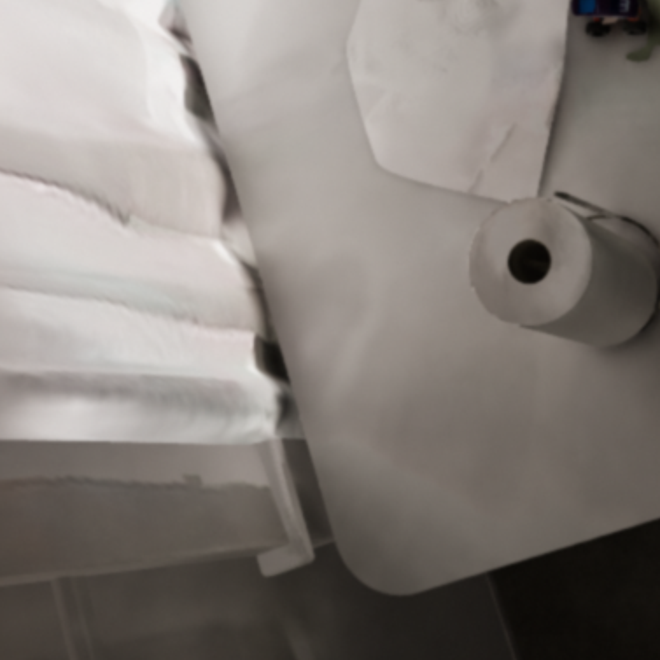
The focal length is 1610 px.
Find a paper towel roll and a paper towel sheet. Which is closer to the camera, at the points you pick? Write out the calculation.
Paper towel roll: pixel (608, 300), depth ≈ 153.0 cm
Paper towel sheet: pixel (431, 70), depth ≈ 185.2 cm
Depths: 153.0 < 185.2
Closer: paper towel roll
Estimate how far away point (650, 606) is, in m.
2.390
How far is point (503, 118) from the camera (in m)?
1.804
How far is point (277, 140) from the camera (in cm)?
193.1
